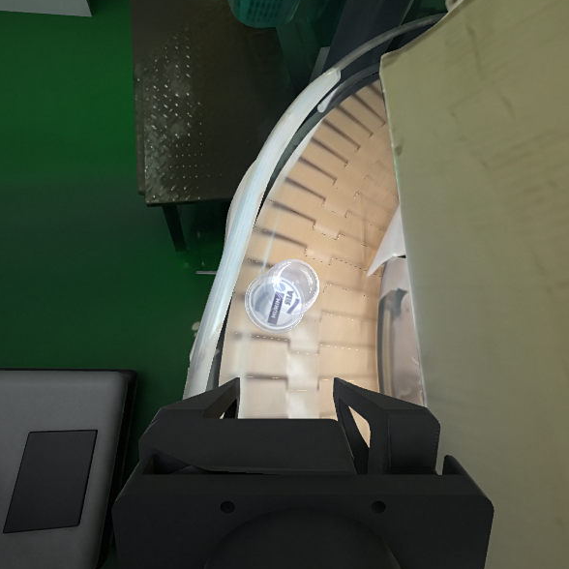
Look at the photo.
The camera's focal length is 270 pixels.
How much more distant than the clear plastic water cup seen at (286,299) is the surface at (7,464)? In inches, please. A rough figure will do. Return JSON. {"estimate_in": 15}
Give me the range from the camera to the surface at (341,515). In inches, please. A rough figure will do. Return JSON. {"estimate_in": 3}
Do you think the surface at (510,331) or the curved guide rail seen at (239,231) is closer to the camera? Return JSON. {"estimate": "surface at (510,331)"}
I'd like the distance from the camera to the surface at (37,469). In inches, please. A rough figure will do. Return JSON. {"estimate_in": 24}
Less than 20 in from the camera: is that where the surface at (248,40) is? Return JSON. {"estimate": false}
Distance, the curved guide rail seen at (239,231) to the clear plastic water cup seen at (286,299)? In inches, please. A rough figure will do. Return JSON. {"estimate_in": 3}
